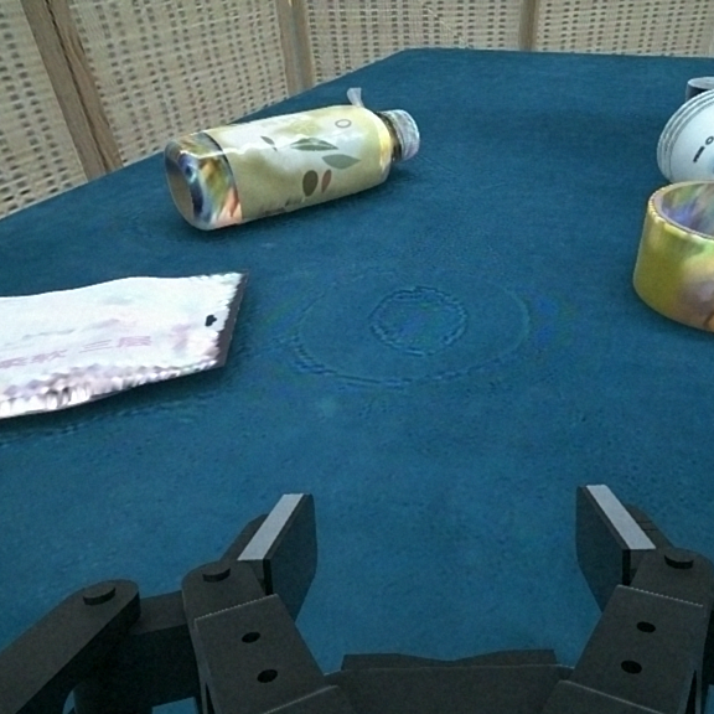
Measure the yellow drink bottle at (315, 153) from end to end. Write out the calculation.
Physical span: about 17.1 cm
Edge pixels: (170, 190), (395, 133)
Span in pixels = sqrt((395 - 170)^2 + (190 - 133)^2) = 232 px
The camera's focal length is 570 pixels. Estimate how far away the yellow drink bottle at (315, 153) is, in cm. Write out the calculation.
Distance = focal length * physical span / span in pixels = 570 * 17.1 / 232 = 42.0 cm
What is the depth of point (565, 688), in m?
0.064
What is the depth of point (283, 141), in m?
0.396
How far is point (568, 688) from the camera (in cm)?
6.4
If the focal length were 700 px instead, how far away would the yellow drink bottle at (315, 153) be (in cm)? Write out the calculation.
Distance = focal length * physical span / span in pixels = 700 * 17.1 / 232 = 51.6 cm
